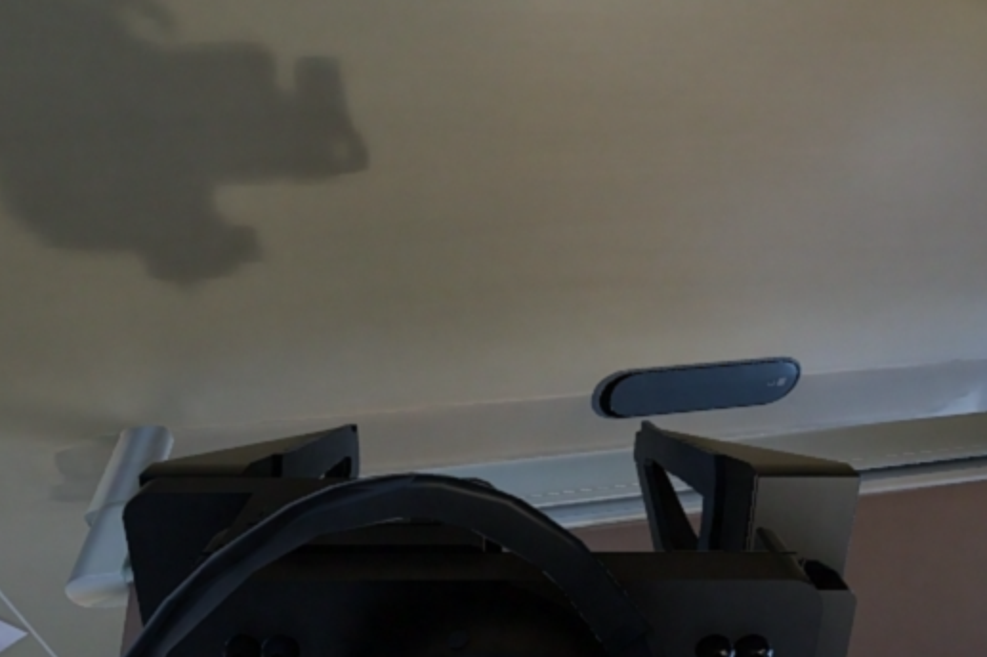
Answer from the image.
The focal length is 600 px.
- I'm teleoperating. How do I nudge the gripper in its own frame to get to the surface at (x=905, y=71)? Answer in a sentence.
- Along the gripper's own axes, the surface at (x=905, y=71) is offset from the fingertips by 28.7 cm right, 13.7 cm up and 27.2 cm forward.
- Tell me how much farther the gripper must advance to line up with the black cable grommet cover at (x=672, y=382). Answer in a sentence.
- In the pointing direction, the distance still to close between the jaws and the black cable grommet cover is 35.5 cm.
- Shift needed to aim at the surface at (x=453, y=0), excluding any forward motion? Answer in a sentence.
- For the TCP to aim directly at the surface at (x=453, y=0), the required in-plane correction is 2.6 cm left and 17.1 cm up.
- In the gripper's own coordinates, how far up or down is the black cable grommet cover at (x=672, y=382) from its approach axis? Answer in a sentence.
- The gripper's vertical error to the black cable grommet cover at (x=672, y=382), expressed in its own frame, is 13.6 cm down.
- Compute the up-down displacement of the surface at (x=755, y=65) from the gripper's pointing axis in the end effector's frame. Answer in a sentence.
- In end-effector coordinates, the vertical delta from the gripper's pointing axis to the surface at (x=755, y=65) is 13.9 cm up.
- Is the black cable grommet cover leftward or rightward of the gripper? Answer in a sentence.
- Aligning the TCP with the black cable grommet cover requires a shift to the right.
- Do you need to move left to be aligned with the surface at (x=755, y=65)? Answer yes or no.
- No
